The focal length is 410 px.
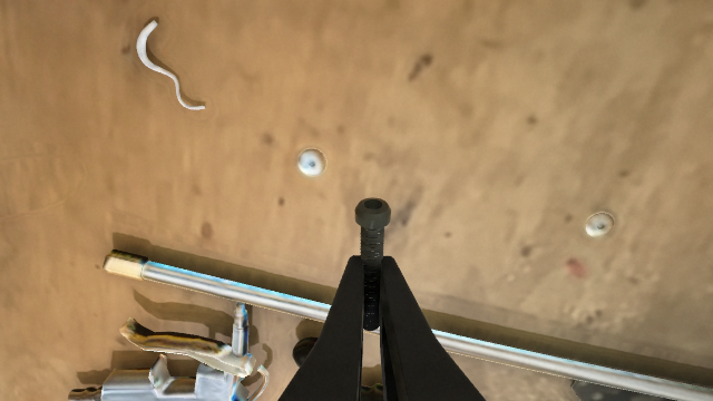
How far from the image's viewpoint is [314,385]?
2.53 inches

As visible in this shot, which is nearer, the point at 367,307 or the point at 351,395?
the point at 351,395

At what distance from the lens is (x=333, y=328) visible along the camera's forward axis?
78 mm

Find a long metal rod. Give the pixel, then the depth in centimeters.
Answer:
(594, 373), 22.1 centimeters

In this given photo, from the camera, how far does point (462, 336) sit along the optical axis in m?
0.225

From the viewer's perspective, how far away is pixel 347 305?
0.084m

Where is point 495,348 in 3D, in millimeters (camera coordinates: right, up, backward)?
(75, -80, -222)

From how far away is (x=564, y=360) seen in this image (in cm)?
22.4

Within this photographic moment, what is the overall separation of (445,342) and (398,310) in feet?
0.501

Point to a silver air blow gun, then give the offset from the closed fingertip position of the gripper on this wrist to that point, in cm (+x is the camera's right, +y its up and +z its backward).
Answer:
(221, 363), offset (-7.9, -7.2, -11.8)

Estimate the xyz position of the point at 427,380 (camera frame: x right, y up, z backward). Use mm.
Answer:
(11, -29, -65)

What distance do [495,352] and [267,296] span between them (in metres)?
0.126

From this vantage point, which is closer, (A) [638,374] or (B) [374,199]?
(B) [374,199]

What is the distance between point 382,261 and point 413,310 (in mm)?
21

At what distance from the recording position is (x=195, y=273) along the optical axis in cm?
22.2

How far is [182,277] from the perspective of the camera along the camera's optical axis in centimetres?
21.9

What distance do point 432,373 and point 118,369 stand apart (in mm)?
263

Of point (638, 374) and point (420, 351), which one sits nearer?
point (420, 351)

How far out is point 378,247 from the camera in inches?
3.94
